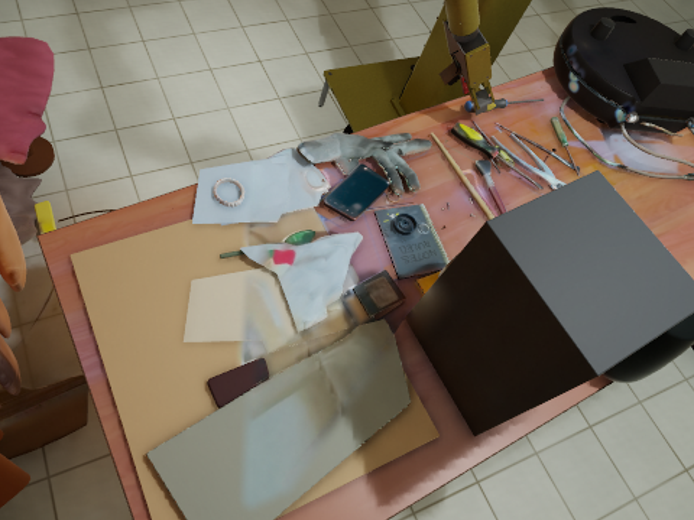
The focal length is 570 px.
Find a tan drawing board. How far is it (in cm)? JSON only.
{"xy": [159, 275], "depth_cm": 85.1}
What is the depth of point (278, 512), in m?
0.700
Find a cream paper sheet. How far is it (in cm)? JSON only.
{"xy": [210, 304], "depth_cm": 83.7}
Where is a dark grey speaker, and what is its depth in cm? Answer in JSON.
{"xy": [580, 259], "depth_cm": 63.6}
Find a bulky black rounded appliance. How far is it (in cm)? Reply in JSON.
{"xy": [613, 49], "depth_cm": 117.3}
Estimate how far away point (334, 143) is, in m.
1.017
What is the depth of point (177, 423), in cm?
74.4
